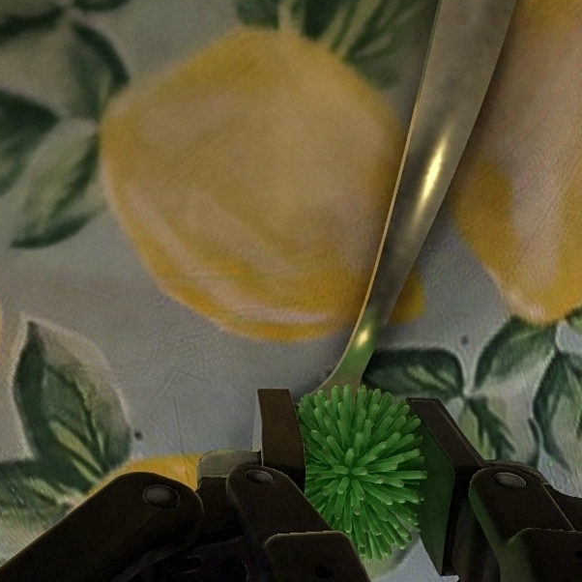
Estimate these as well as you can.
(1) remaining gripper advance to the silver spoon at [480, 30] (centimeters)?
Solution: around 1.4cm
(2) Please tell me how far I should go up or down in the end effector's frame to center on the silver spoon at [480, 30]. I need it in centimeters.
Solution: up: 8.4cm
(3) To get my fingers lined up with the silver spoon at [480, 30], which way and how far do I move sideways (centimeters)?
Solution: right: 2.5cm
